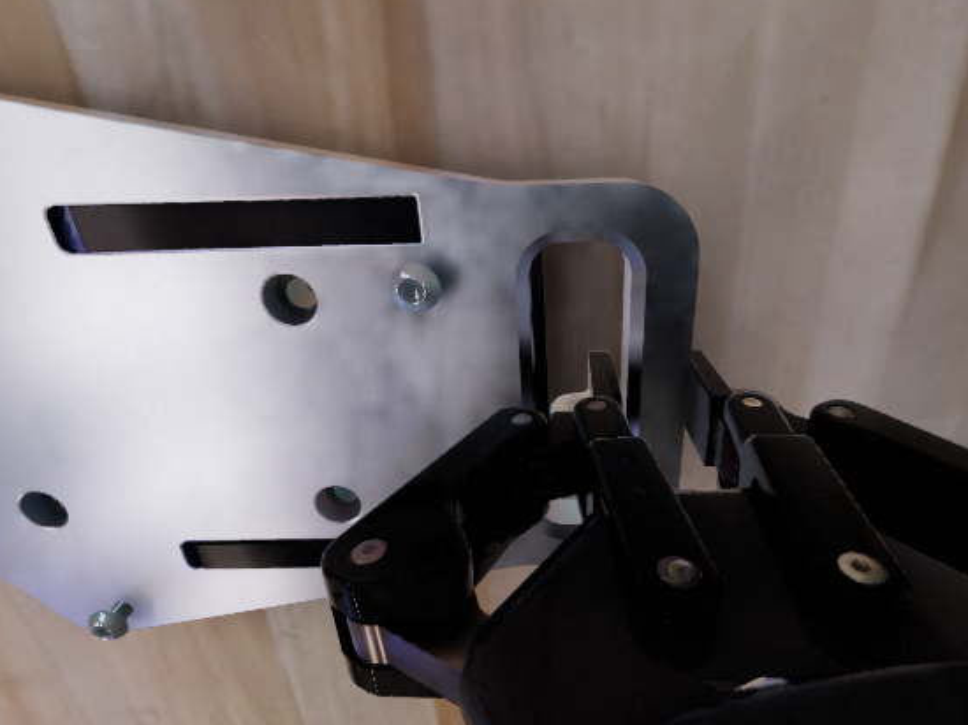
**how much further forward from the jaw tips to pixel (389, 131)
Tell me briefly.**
Roughly 1.5 centimeters ahead of the tips.

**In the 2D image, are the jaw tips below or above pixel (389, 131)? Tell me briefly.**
The jaw tips appear below pixel (389, 131) in the 2D image.

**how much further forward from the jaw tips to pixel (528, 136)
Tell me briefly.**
Roughly 2.0 centimeters ahead of the tips.

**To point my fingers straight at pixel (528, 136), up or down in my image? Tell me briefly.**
Up, in the camera frame.

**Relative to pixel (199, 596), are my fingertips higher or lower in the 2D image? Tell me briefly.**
The fingertips are higher in the 2D image.

